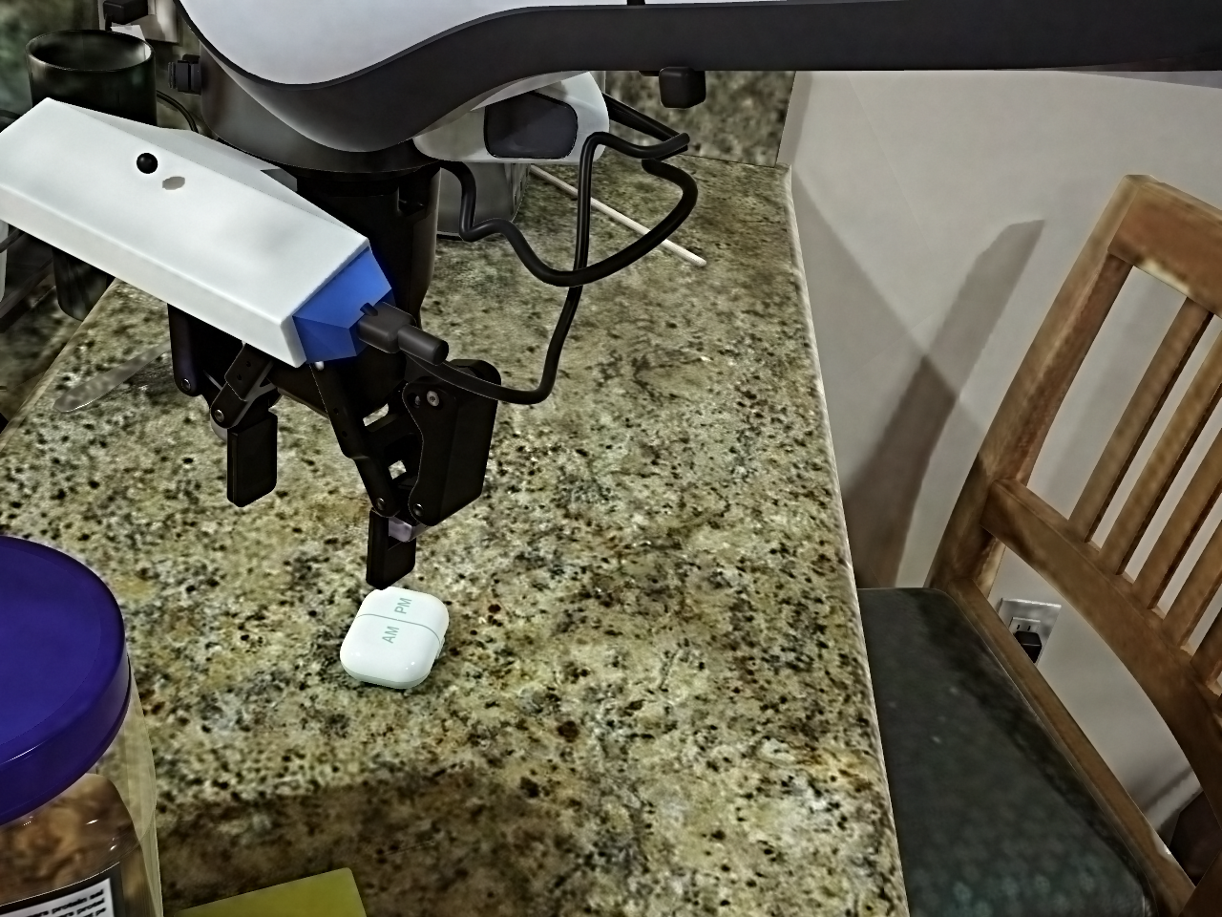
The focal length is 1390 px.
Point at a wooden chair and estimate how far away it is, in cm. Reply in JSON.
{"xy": [973, 735], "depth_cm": 116.6}
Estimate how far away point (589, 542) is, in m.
0.785
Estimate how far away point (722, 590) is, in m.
0.765
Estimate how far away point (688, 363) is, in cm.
96.5
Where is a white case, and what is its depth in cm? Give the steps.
Position in the image: (377, 645)
Edges: (350, 627), (441, 648)
Size in pixels = √((441 − 350)² + (648 − 627)²) = 93 px
Physical size ≈ 4.6 cm
Distance = focal length × physical size ÷ size in pixels = 1390 × 4.6 ÷ 93 = 68.8 cm
